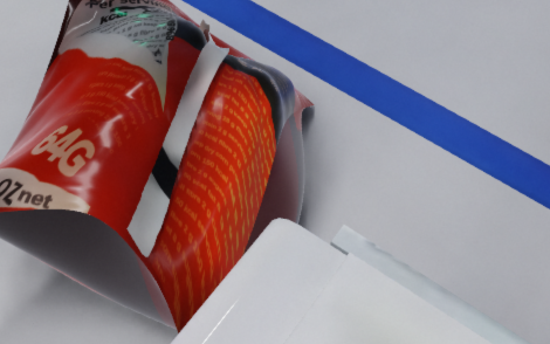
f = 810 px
the red snack bag @ 119,197 camera range:
26.6 cm.
straight-line distance the red snack bag @ 119,197 to pixel 151,140:
2.5 cm.
less depth (pixel 282,160 vs pixel 356,40):
Pixel 282,160.
pixel 19,279 distance from lens:
33.0 cm.
measured distance pixel 73,262 to pixel 399,32:
22.3 cm.
more distant of pixel 151,140 / pixel 399,32:
Pixel 399,32.
